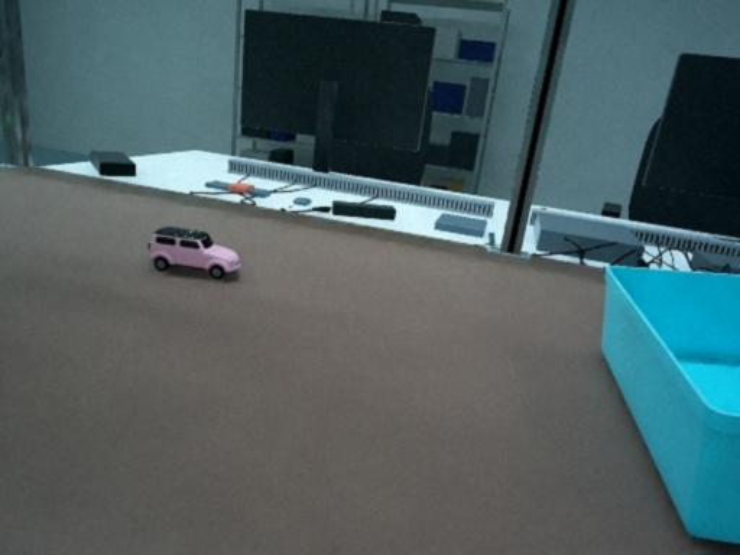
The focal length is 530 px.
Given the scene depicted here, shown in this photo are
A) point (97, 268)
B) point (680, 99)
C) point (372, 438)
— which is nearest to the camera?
point (372, 438)

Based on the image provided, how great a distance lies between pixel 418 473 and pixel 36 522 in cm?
25.1

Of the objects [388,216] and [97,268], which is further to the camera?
[388,216]

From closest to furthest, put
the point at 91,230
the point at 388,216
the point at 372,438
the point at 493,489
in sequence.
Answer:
1. the point at 493,489
2. the point at 372,438
3. the point at 91,230
4. the point at 388,216

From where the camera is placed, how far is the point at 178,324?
1.933 feet

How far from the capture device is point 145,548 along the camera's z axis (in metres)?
0.310

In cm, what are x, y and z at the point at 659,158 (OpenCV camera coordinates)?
(79.9, -32.9, 146.1)

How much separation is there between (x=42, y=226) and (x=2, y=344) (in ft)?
1.424

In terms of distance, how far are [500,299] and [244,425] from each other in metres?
0.478

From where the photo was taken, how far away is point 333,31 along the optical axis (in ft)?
5.182

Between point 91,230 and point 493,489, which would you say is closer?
point 493,489

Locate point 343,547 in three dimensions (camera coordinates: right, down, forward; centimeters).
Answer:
(-1.7, 16.6, 32.7)

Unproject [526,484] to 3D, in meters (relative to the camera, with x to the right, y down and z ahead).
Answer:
(0.119, 0.158, 0.403)

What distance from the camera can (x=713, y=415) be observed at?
0.333 metres

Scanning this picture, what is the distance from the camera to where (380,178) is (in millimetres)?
2541

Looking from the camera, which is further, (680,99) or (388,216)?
(680,99)

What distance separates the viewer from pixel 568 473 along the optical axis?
423 mm

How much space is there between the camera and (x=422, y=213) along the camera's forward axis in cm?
139.7

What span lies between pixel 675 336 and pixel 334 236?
0.607 m

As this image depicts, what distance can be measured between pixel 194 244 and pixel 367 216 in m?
0.585

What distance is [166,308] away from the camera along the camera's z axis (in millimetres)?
625

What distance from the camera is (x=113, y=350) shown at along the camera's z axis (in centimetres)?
51.9

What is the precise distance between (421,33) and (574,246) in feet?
2.598
